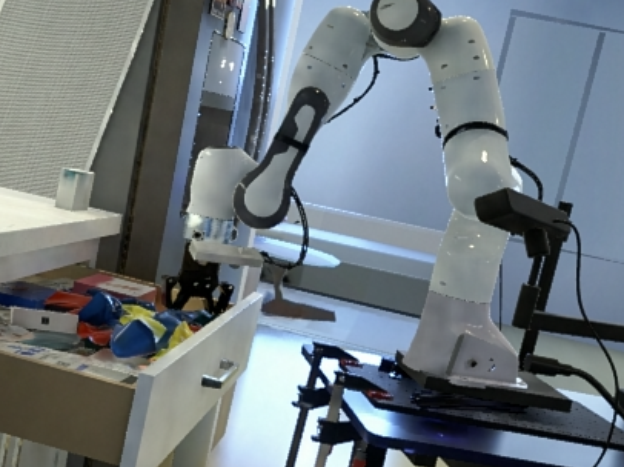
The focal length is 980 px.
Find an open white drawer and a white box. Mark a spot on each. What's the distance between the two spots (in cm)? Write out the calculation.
Open white drawer: pixel (171, 409), depth ≈ 131.6 cm
White box: pixel (65, 321), depth ≈ 149.5 cm
Offset in the image plane ≈ 21.0 cm
Depth offset = 149.5 - 131.6 = 17.9 cm
Total distance = √(offset in the image plane² + depth offset²) = √(21.0² + 17.9²) = 27.6 cm
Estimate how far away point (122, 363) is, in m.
1.414
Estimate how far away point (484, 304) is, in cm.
170.7
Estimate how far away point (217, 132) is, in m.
2.289
